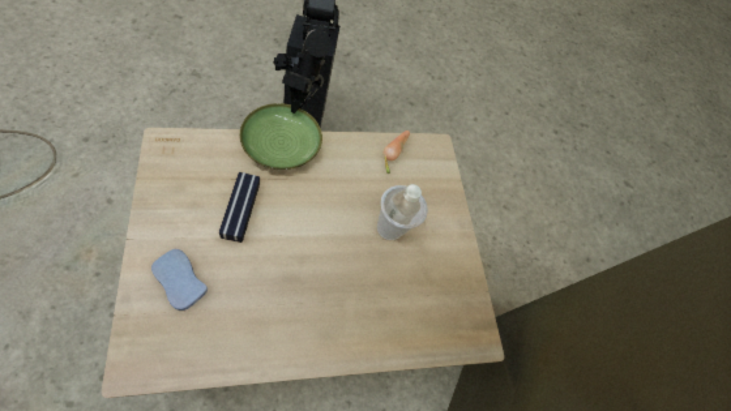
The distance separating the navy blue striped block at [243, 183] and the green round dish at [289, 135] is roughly 193 millimetres.
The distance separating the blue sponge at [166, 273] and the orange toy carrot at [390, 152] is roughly 590 millimetres.
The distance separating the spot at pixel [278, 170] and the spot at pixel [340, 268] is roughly 287 millimetres.
